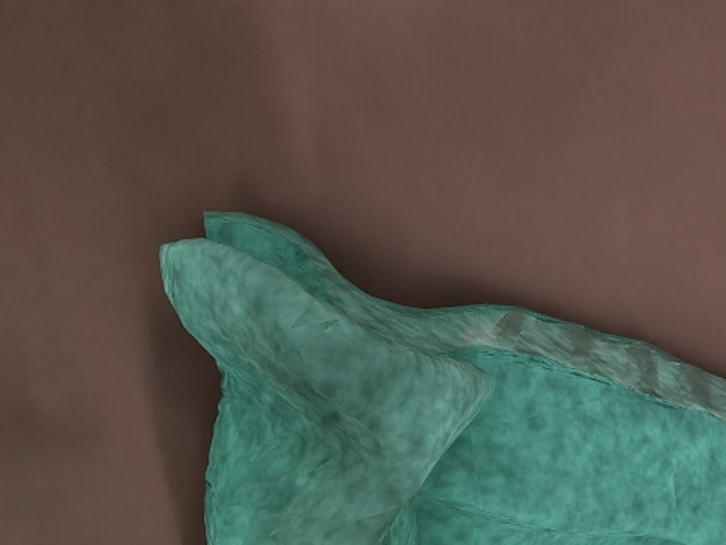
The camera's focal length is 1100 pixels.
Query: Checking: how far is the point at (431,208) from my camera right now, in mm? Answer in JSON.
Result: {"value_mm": 198}
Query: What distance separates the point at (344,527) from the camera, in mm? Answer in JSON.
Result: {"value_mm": 164}
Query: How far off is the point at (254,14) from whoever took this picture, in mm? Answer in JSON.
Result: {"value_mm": 182}
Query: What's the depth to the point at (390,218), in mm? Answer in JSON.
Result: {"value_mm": 197}
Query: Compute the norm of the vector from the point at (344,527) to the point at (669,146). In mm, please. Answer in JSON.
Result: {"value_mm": 95}
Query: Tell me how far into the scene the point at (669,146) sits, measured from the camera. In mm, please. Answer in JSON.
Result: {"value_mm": 205}
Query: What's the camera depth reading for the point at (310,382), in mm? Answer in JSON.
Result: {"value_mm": 152}
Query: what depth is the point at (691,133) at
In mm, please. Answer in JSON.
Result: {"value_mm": 205}
